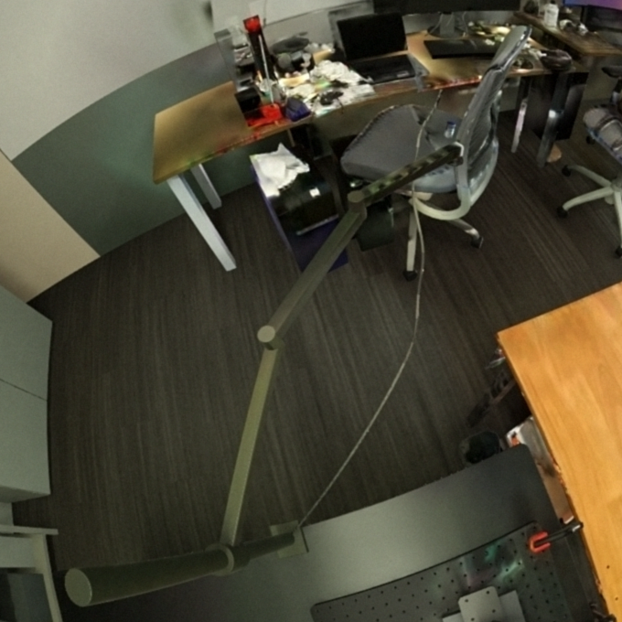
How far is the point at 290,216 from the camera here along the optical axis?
1460mm

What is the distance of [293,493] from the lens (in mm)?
1404

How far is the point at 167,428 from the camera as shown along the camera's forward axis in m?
1.66

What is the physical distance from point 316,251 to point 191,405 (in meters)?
0.90

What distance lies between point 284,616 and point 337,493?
82.9 centimetres

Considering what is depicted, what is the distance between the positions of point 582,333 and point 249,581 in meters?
0.88

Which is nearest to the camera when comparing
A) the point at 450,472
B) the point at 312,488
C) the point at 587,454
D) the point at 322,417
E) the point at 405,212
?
the point at 587,454

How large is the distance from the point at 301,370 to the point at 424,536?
109.6 cm

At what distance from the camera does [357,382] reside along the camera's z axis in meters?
1.57

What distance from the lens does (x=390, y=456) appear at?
4.569 feet

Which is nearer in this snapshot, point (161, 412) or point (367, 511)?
point (367, 511)

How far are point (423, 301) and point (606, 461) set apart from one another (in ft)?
3.85

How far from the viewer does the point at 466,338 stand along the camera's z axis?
5.088ft

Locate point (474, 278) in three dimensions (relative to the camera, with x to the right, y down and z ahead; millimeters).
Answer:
(758, -161, 1678)

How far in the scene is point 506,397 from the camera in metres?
1.39

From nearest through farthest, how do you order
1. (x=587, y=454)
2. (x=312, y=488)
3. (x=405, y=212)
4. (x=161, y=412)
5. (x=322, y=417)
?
(x=587, y=454), (x=312, y=488), (x=322, y=417), (x=161, y=412), (x=405, y=212)

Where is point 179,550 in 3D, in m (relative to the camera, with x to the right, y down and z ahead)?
(-0.592, 1.014, 1.370)

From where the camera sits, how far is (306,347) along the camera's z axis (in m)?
1.70

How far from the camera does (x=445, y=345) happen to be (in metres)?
1.56

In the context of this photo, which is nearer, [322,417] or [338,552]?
[338,552]

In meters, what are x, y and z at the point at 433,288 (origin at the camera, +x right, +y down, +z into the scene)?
(0.558, -0.108, 1.699)

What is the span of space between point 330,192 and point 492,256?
2.846ft

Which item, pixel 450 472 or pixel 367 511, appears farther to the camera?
pixel 450 472
